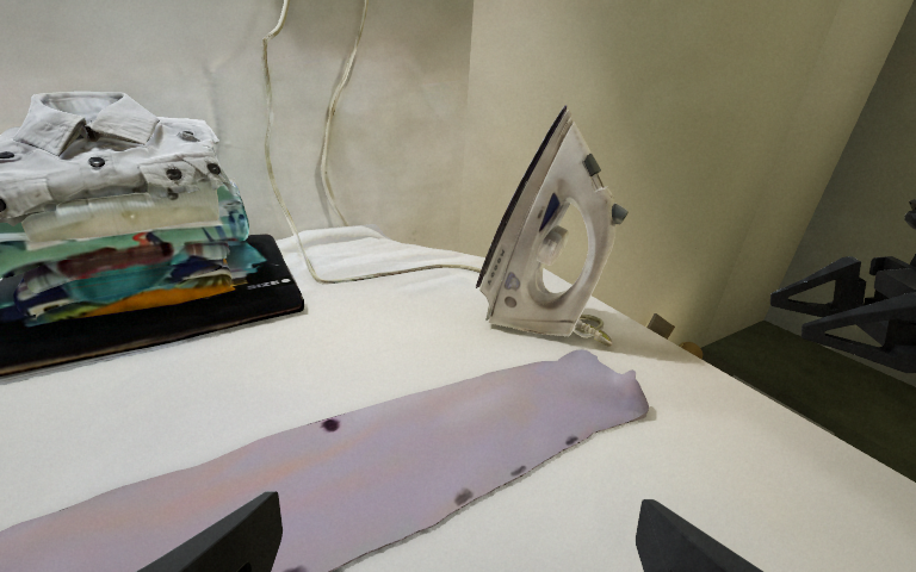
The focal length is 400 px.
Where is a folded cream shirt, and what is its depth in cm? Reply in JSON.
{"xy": [127, 217], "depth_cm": 40.4}
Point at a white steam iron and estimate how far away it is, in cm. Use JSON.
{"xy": [534, 238], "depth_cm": 44.1}
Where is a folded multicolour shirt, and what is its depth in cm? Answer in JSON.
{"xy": [113, 263], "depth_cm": 41.3}
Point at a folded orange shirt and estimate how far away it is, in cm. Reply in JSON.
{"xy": [87, 308], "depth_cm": 42.2}
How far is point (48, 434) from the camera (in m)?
0.33
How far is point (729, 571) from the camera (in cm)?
6.8
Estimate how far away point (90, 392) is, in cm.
37.1
